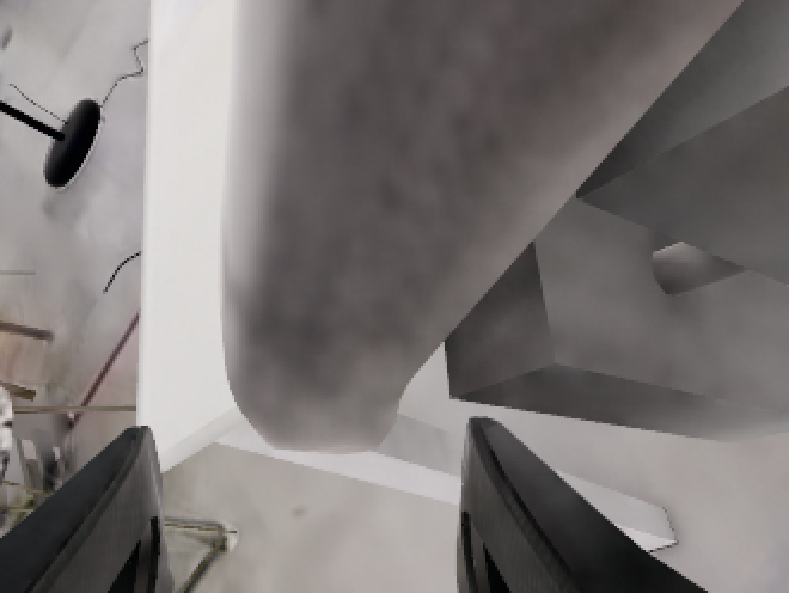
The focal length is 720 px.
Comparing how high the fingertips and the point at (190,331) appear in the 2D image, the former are lower.
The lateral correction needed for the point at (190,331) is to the left.
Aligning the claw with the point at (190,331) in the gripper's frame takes 8 centimetres left and 20 centimetres down.
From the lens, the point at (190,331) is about 47 centimetres away.
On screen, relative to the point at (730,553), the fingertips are higher.
